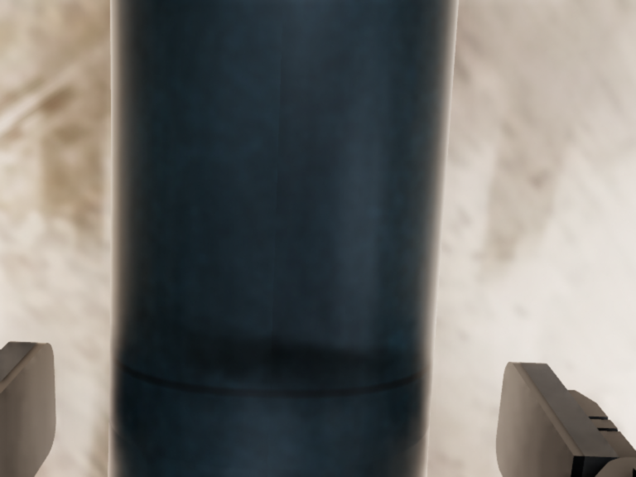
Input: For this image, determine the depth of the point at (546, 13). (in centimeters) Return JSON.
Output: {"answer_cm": 16.1}
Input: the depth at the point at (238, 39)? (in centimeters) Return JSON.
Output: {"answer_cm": 10.5}
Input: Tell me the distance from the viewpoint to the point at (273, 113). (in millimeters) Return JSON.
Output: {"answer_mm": 107}
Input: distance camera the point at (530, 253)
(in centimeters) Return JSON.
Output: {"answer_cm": 17.4}
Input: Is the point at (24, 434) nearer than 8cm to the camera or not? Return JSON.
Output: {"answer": false}
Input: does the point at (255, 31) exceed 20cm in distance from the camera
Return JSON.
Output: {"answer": false}
